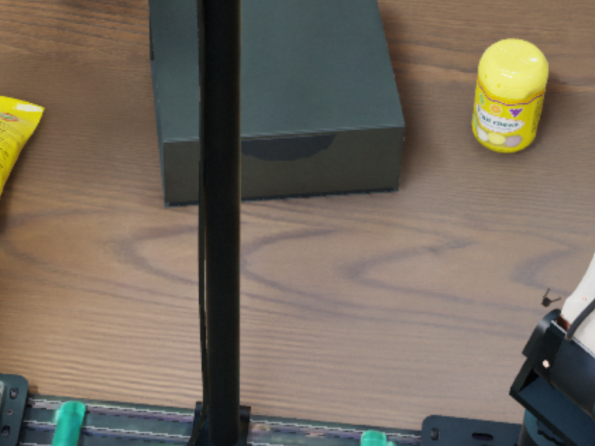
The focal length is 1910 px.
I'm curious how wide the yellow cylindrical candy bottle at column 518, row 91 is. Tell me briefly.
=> 0.06 m, roughly.
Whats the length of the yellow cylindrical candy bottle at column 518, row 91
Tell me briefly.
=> My estimate is 0.10 m.
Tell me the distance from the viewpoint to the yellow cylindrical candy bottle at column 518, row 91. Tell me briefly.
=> The depth is 1.60 m.
